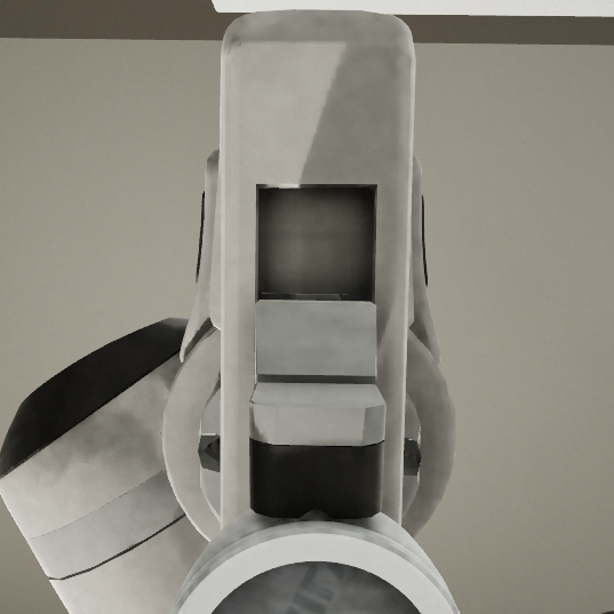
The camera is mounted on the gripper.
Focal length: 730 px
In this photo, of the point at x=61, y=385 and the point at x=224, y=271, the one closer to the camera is the point at x=224, y=271.
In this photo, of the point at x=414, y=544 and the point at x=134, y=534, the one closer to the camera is the point at x=414, y=544.
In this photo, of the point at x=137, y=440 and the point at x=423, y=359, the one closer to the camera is the point at x=423, y=359.
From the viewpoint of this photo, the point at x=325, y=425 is 9.1 cm away.
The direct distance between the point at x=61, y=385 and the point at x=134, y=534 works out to 6.4 cm.
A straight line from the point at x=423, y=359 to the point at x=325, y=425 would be 12.6 cm long.
